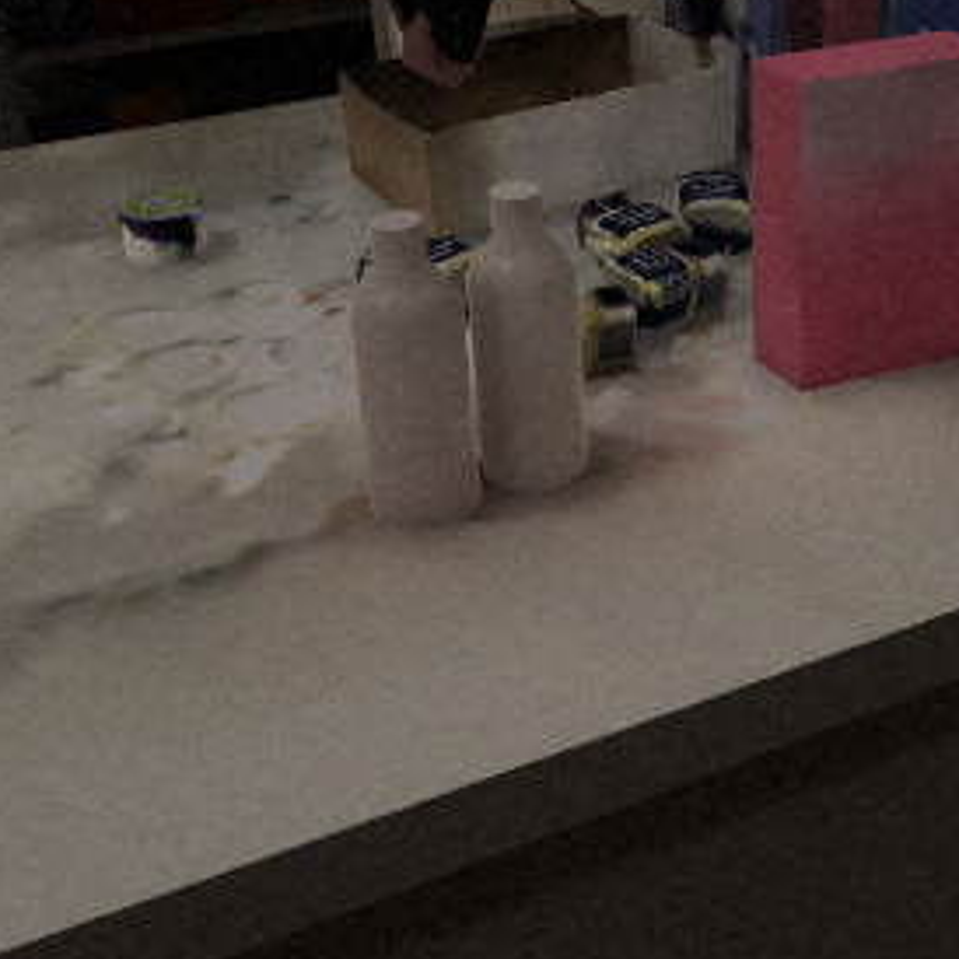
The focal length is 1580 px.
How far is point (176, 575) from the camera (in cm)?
54.2
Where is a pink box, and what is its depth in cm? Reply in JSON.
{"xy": [894, 271], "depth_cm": 64.3}
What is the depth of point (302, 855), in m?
0.432
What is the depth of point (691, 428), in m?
0.625
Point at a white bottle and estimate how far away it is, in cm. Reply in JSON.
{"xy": [533, 337], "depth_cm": 56.0}
